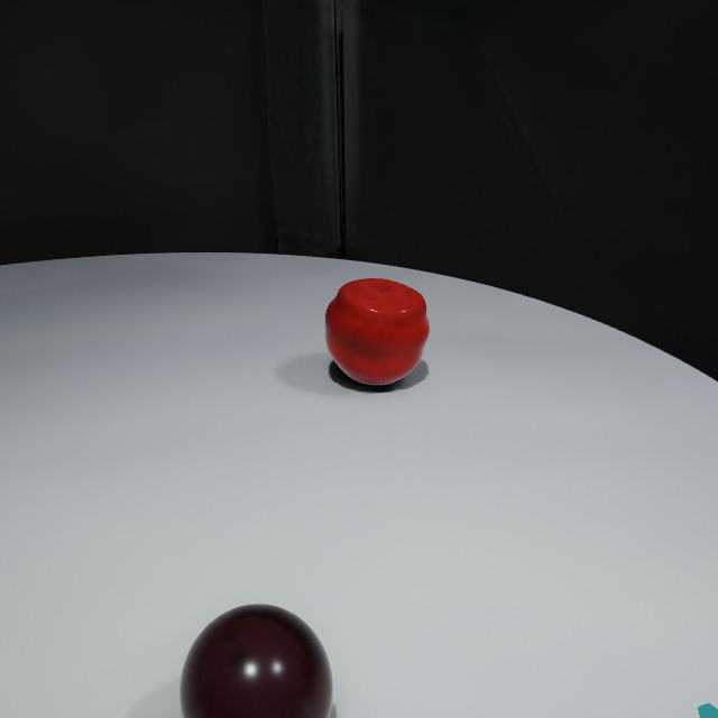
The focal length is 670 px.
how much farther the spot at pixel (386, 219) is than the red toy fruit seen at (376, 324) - 469 mm.
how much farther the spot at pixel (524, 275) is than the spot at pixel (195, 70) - 180 mm.
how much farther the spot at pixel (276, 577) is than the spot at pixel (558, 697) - 61 mm.
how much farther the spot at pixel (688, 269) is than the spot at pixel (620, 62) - 169 mm.
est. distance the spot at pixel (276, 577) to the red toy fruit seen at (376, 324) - 196 mm.
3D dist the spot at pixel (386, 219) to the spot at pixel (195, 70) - 309 mm.
